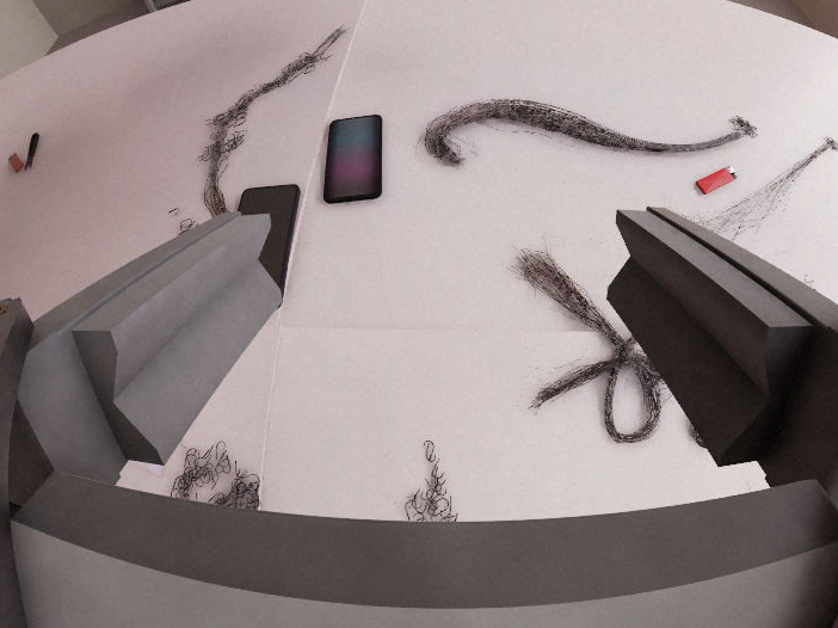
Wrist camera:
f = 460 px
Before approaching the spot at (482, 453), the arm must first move 0.033m to the right and 0.263m down.
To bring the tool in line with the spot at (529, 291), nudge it right.
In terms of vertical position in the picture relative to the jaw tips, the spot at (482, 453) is further down.
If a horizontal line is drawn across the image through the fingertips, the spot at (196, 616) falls below it.
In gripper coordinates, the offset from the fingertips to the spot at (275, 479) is 0.168m to the left, 0.292m down and 0.190m forward.
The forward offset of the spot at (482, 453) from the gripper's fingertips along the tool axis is 0.211m.
